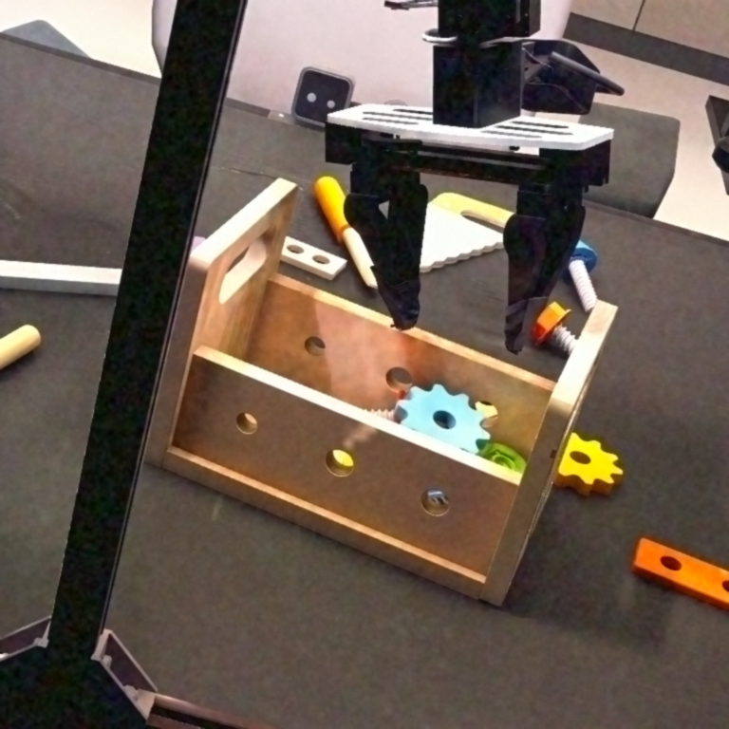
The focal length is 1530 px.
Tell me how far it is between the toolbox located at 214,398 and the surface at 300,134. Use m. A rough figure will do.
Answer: 0.52
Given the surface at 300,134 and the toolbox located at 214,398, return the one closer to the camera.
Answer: toolbox located at 214,398
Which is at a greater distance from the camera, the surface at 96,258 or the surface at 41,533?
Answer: surface at 96,258
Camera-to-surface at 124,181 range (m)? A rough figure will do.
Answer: 1.11
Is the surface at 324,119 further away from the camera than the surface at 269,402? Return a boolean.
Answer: true
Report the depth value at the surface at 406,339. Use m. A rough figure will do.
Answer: 0.87
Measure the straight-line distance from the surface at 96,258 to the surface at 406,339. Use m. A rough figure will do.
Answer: 0.25
